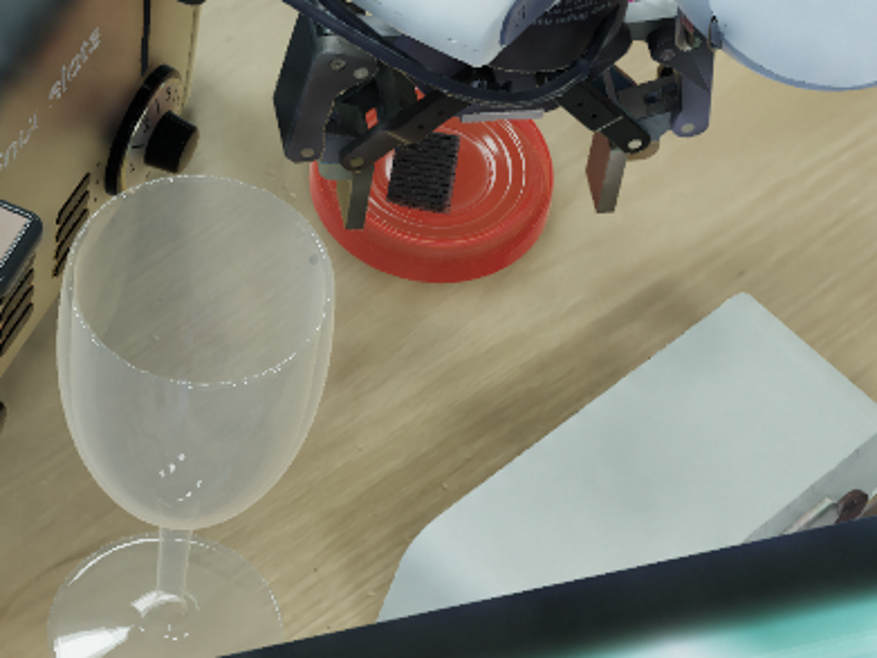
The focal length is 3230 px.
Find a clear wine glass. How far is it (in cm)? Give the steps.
Location: (238, 389)
Opposite edges: (65, 414), (313, 422)
Size in pixels = √((313 - 65)² + (422 - 414)²) = 248 px
Real size ≈ 7.4 cm
Depth = focal length · real size / size in pixels = 3230 · 7.4 / 248 = 96.4 cm
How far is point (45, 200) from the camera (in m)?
1.10
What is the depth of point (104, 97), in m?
1.12
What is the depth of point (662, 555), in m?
1.09
